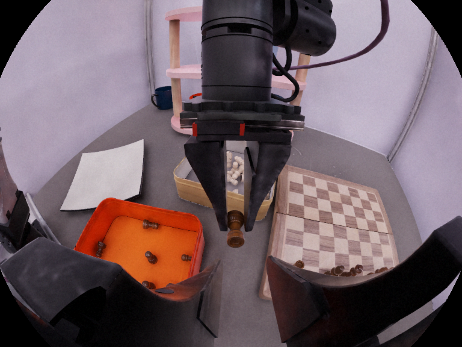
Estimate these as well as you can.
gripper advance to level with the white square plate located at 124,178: 231 millimetres
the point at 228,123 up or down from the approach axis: Up
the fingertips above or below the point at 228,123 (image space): Below
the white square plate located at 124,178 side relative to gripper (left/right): Left
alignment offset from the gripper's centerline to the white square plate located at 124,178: 254 millimetres left; 54 millimetres down
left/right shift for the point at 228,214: 12 millimetres left
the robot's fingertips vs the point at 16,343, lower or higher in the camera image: Higher
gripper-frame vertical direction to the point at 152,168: Down
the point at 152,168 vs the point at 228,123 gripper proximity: The point at 228,123
